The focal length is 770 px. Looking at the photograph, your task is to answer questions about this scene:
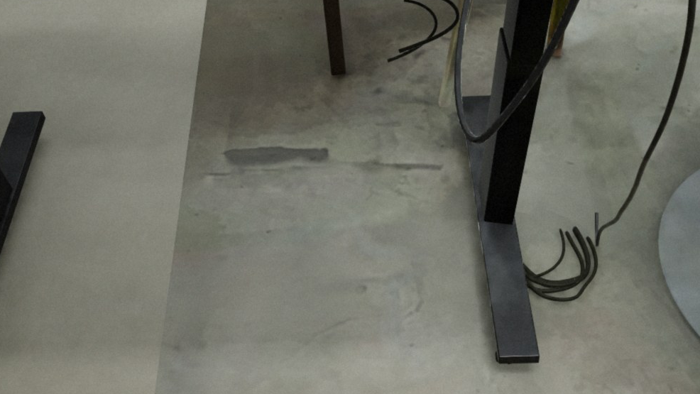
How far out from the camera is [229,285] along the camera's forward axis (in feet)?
4.638

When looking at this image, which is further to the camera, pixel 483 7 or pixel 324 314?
pixel 483 7

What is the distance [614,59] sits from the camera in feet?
5.763

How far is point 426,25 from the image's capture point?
1862 millimetres

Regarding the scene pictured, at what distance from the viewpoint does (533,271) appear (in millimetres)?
1407

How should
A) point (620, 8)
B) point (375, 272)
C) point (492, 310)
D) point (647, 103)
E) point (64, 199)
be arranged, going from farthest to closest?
point (620, 8)
point (647, 103)
point (64, 199)
point (375, 272)
point (492, 310)

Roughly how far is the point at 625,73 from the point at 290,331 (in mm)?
961

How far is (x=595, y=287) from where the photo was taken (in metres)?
1.380

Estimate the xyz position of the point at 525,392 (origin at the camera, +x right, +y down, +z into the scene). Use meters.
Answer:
(0.285, 0.319, 1.260)

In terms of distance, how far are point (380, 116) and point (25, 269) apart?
776 mm

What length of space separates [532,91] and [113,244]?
83.7 centimetres

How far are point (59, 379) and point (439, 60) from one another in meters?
1.048

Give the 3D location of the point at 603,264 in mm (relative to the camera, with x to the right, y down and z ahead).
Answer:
(463, 123, 1410)

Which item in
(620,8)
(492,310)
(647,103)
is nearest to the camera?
(492,310)

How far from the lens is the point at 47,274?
1446 millimetres

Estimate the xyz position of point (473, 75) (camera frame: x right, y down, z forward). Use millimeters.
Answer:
(278, -274, 1743)

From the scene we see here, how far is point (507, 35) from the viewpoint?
1.124 meters

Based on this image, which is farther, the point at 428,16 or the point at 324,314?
the point at 428,16

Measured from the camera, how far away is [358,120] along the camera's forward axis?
5.473 feet

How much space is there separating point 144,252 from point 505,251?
2.213ft

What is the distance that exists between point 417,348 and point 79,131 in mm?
888

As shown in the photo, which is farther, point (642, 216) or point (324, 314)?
point (642, 216)

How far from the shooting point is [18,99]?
5.758ft
